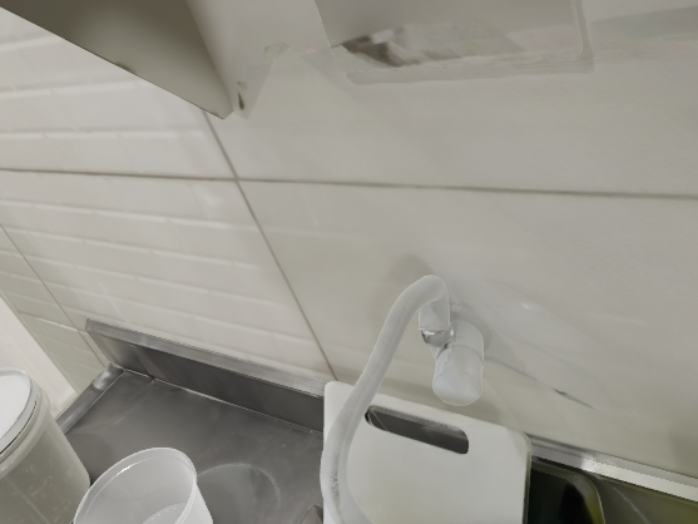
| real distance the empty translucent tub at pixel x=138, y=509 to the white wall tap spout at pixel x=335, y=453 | 56.5 centimeters |
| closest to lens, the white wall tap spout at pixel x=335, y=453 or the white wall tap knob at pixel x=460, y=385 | the white wall tap spout |
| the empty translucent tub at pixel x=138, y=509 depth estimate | 92.8 centimeters |
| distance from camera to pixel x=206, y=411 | 107.2 centimeters |
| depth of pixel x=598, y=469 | 69.1 centimeters |
